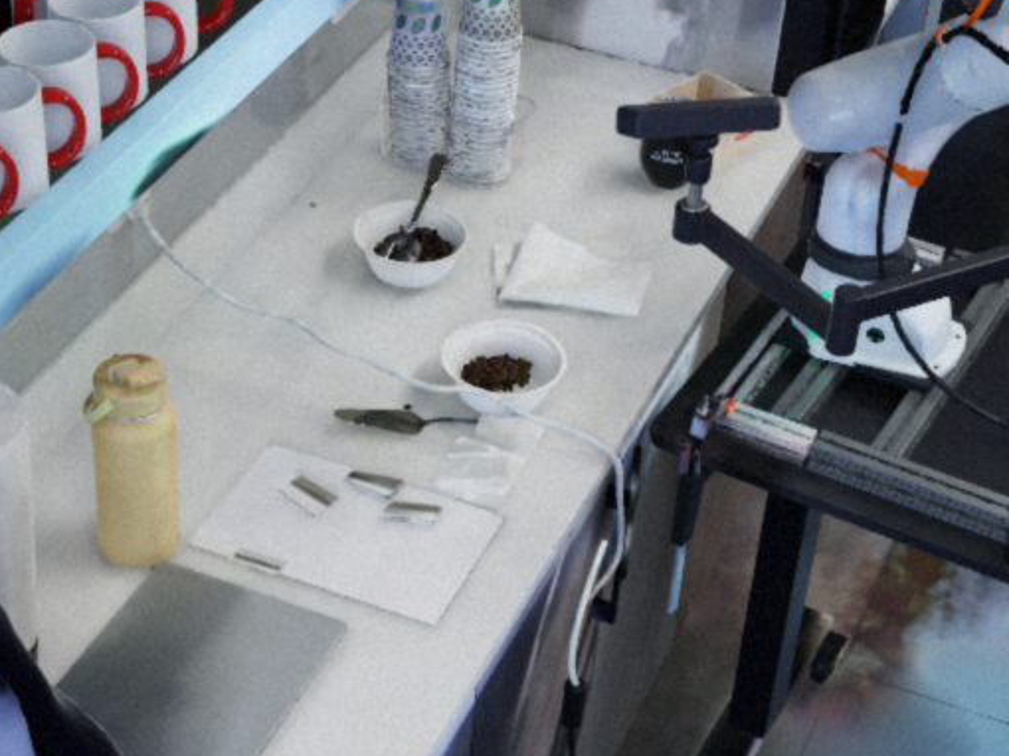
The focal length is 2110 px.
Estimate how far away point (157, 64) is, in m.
1.858
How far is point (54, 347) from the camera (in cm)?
244.8
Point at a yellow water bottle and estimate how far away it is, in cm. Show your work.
Pixel: (127, 533)
Opposite edges: (95, 487), (178, 481)
Apparent size = √((178 - 95)² + (487 - 481)²) = 83 px
Physical size ≈ 9.0 cm
Depth = focal length × physical size / apparent size = 2110 × 9.0 / 83 = 228.8 cm
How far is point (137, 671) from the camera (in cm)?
218.3
